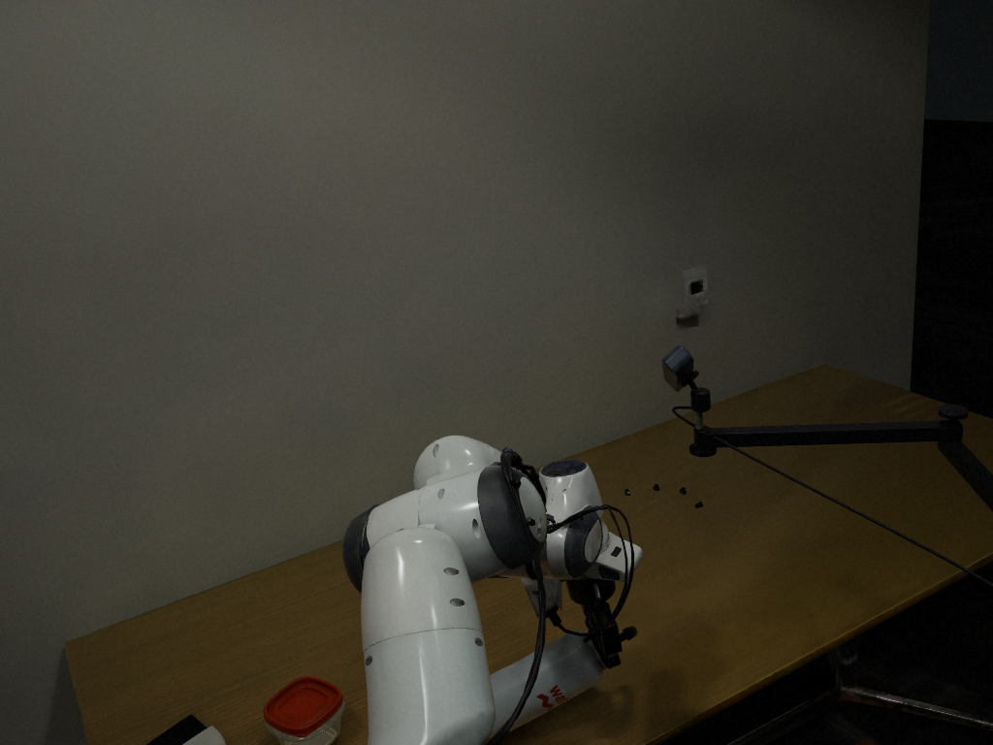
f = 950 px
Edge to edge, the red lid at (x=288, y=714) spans 0.4ft.
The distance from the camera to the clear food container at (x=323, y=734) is 5.0ft.
